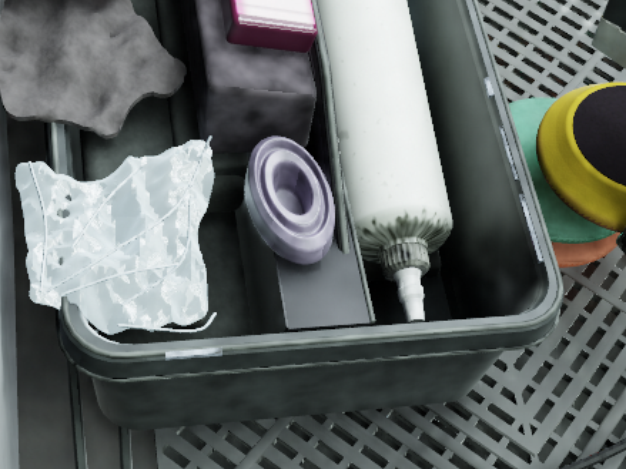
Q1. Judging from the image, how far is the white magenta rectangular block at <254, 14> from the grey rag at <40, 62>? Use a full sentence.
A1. The white magenta rectangular block at <254, 14> and the grey rag at <40, 62> are 0.122 m apart.

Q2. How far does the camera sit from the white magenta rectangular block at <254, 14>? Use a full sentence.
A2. The white magenta rectangular block at <254, 14> appears at a camera distance of 0.615 m.

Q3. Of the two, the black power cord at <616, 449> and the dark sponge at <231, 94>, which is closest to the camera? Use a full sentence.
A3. Measured from the camera, the closer of the black power cord at <616, 449> and the dark sponge at <231, 94> is the dark sponge.

